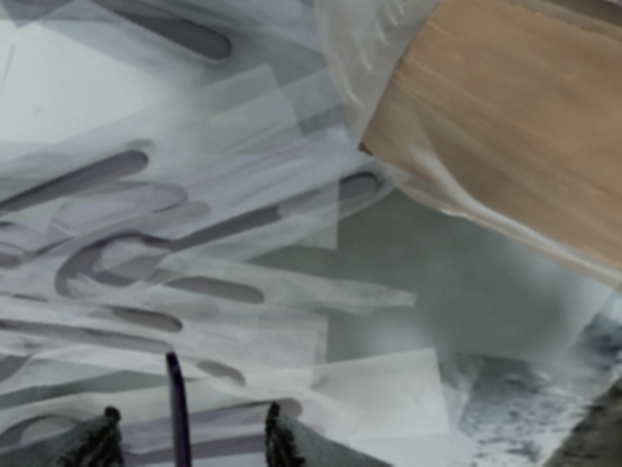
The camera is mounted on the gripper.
Tell me whether the wrapped utensil seen at 418,389 is left or right of the end effector.
[A] right
[B] left
Answer: [A] right
How far to go forward till I'm level with the wrapped utensil seen at 418,389?
[A] 35.3 centimeters
[B] 16.5 centimeters
[C] 75.7 centimeters
[D] 7.7 centimeters
Answer: [B] 16.5 centimeters
